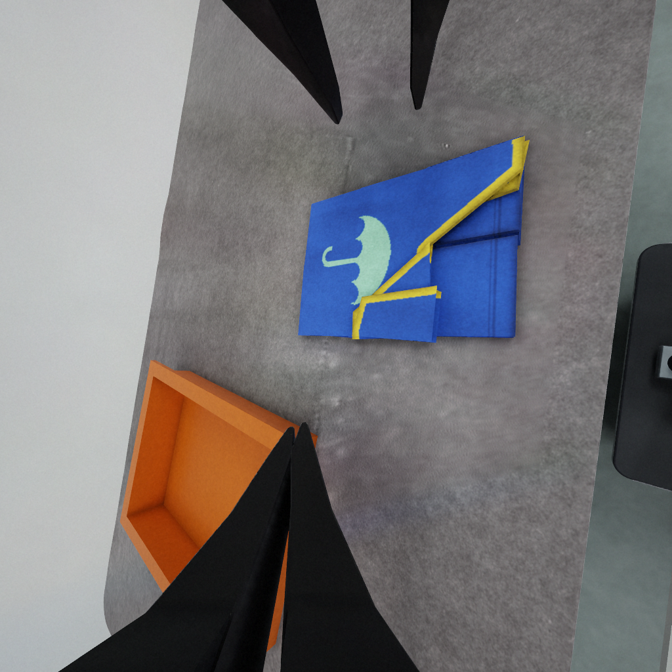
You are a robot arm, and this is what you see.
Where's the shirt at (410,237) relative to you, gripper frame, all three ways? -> right by 0.085 m, then up by 0.022 m, then forward by 0.218 m
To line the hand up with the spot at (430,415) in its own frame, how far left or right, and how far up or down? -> right by 0.101 m, then down by 0.115 m
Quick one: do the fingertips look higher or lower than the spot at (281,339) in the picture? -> lower
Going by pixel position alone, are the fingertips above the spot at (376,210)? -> no
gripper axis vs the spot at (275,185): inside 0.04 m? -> no
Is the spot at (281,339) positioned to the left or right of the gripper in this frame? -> left
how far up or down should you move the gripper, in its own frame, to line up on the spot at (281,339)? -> down by 0.124 m
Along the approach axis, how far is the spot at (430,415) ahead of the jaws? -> 0.125 m
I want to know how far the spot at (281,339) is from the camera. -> 0.410 m
